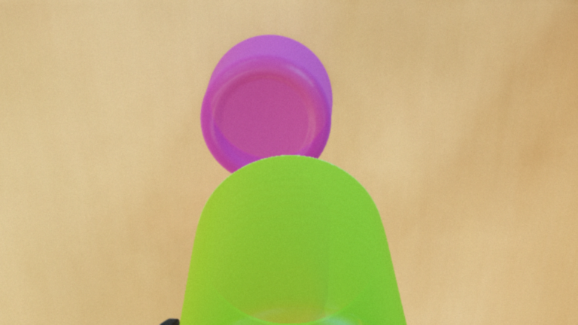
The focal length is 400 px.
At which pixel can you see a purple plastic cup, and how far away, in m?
[257, 96], 0.165 m

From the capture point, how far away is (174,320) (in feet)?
0.341
